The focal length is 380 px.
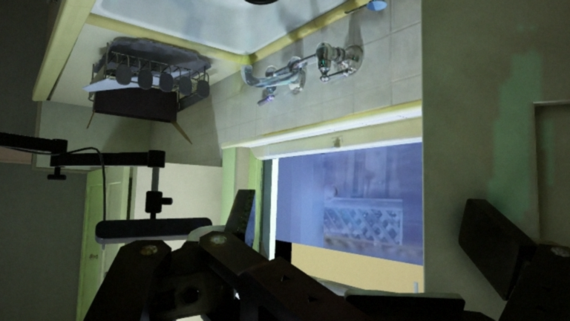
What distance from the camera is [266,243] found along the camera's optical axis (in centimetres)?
141.1

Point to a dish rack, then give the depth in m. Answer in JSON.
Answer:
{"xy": [142, 61], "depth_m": 1.292}

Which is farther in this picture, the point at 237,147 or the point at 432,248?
the point at 237,147

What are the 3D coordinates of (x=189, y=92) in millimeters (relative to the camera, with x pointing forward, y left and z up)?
(1186, 296, 211)

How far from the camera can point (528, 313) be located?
0.081 m

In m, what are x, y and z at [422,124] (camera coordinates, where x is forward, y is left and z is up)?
(0.175, -0.063, 0.017)

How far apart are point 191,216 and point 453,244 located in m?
1.259

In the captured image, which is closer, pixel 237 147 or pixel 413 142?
pixel 413 142

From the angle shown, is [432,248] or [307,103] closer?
[432,248]

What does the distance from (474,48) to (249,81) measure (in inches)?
28.21

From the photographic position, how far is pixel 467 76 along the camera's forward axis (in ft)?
0.556

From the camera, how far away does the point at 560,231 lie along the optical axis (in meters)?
0.153

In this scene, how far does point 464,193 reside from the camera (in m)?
0.165

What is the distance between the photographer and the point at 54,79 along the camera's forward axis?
1532 mm

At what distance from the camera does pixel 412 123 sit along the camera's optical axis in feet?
2.762

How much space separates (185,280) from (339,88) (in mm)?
887

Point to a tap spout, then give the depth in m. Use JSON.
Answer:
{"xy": [263, 82], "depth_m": 0.875}

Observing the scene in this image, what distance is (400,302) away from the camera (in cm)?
9.6

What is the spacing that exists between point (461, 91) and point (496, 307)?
9.2 centimetres
